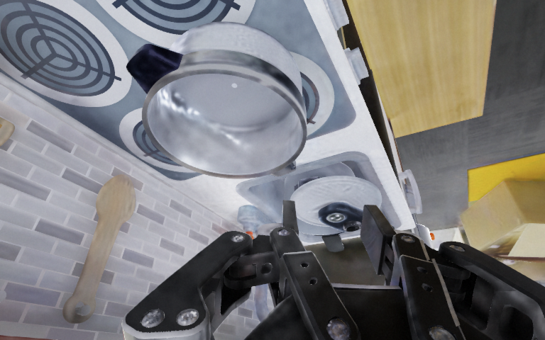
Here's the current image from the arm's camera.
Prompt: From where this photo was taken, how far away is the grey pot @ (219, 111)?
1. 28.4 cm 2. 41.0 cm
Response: 1

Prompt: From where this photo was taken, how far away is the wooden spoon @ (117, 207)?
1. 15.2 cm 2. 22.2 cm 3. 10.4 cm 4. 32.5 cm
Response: 4

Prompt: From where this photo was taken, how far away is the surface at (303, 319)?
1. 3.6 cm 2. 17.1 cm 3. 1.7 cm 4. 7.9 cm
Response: 4

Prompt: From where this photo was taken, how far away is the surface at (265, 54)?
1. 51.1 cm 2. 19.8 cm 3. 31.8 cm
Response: 2

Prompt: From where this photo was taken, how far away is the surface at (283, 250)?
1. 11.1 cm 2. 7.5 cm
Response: 1

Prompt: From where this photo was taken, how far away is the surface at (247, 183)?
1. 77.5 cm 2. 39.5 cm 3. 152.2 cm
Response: 2

